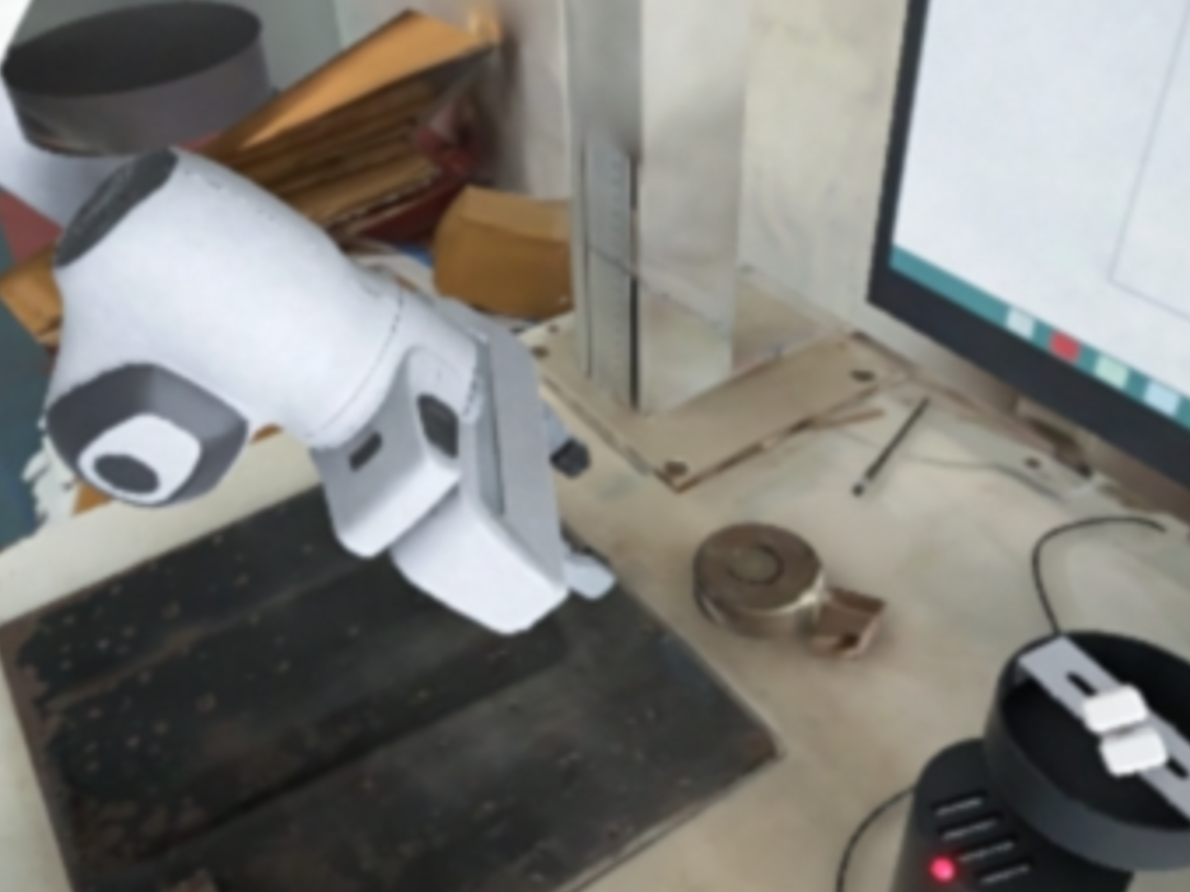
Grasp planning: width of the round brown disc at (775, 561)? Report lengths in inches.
2.7 in.
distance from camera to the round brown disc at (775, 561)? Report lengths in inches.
24.0 in.
